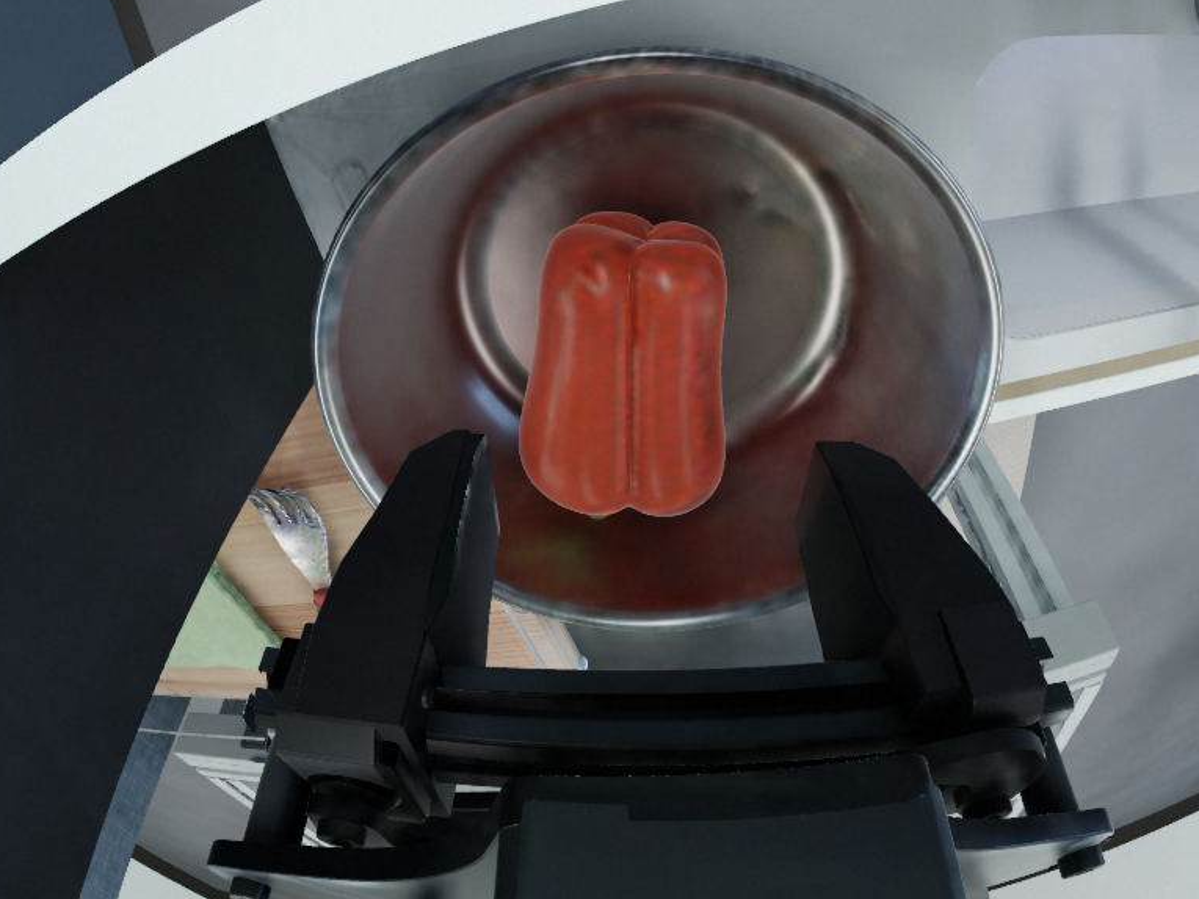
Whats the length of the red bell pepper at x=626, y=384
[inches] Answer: 2.2 in.
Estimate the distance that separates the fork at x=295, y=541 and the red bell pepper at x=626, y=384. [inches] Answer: 6.6 in.
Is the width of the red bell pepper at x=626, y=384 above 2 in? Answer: No.
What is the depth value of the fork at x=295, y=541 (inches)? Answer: 9.1 in.
